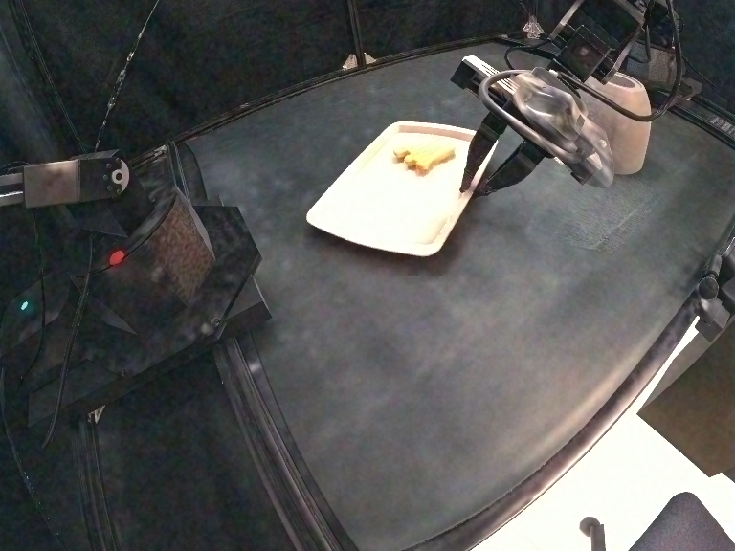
How far apart are the yellow toy fries at pixel x=433, y=147 and the spot at x=1, y=427 in real space, point to point (meters)? 0.571 meters
Which of the spot at x=306, y=89 and the yellow toy fries at pixel x=433, y=147 is at the greater distance from the camera? the spot at x=306, y=89
Tell me if the spot at x=54, y=90 is beyond 0.3 meters from the camera. yes
Compare the depth of the spot at x=504, y=4 and the spot at x=1, y=427. Which is farther? the spot at x=504, y=4
What's the camera's distance to the spot at x=688, y=261 (meters)? 0.286 meters
Of the spot at x=293, y=253 and the spot at x=285, y=12, which one is farther from the camera? the spot at x=285, y=12
Can you measure the spot at x=54, y=90 to the spot at x=293, y=253 (meters)? 0.543 meters
